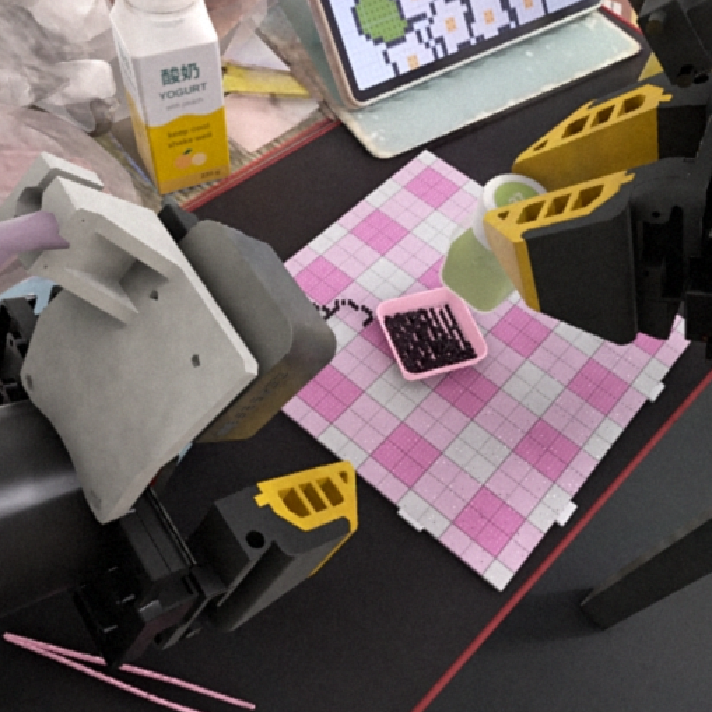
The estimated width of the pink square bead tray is 5.0 cm.
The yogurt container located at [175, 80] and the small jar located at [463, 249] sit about 20.4 cm from each other.
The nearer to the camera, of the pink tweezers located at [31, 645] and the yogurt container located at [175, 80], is the pink tweezers.
